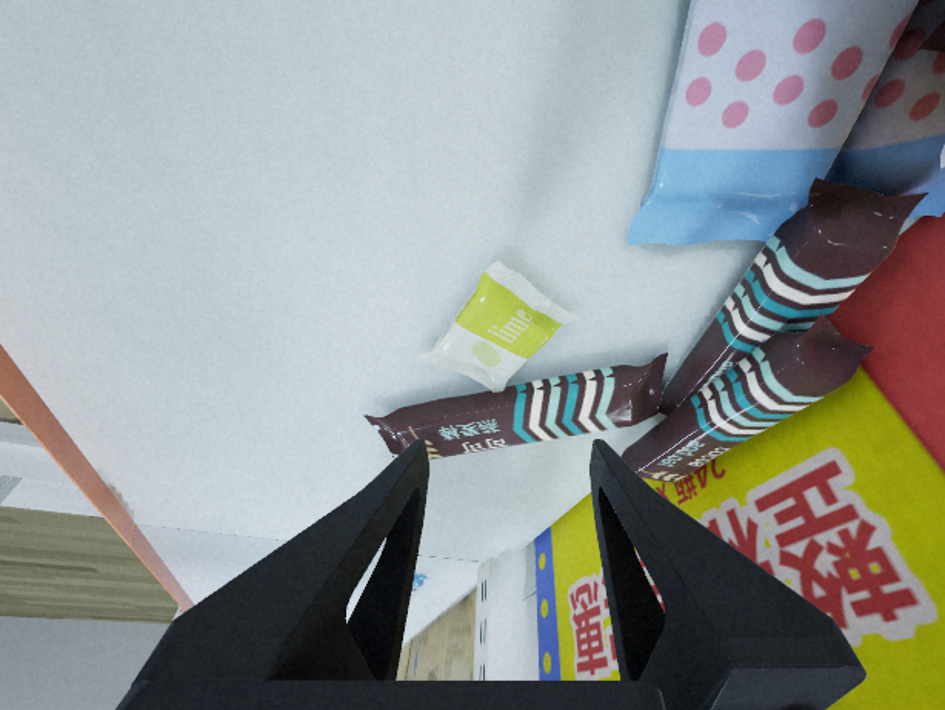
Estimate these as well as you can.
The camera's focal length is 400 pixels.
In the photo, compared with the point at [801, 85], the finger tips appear lower.
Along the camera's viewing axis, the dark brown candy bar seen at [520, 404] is 181 millimetres out.
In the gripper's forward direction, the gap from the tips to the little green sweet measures 46 millimetres.
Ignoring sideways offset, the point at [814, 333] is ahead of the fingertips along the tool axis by 22 millimetres.
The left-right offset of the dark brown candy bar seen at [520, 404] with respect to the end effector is 5 millimetres to the right.
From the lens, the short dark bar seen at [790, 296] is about 128 millimetres away.
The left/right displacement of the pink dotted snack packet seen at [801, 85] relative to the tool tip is 69 millimetres to the right.
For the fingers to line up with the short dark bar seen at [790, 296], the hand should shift 89 millimetres to the right.
